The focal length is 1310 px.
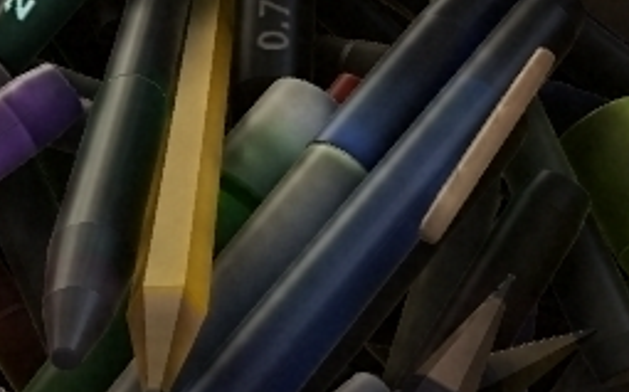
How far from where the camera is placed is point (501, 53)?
158 mm

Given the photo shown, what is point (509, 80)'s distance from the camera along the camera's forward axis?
15.6 centimetres

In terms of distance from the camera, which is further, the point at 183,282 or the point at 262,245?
the point at 262,245

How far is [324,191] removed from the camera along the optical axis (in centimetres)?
15.3

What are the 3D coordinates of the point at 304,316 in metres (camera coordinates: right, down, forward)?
(-0.001, 0.012, 0.132)

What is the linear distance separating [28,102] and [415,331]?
5.4cm

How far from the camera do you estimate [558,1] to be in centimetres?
16.4

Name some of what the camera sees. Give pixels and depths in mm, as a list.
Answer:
- dark pen (144, 40): 168 mm

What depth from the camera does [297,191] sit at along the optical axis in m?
0.153

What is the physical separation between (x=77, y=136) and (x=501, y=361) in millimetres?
61

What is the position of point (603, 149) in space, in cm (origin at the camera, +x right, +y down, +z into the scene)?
(3.6, -0.6, 16.6)

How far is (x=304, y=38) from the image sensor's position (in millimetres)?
186

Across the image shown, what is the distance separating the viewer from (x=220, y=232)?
0.158 m

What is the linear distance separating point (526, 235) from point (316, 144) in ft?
0.088

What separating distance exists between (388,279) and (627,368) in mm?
32

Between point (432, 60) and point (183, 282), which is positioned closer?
point (183, 282)

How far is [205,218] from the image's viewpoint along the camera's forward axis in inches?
5.45
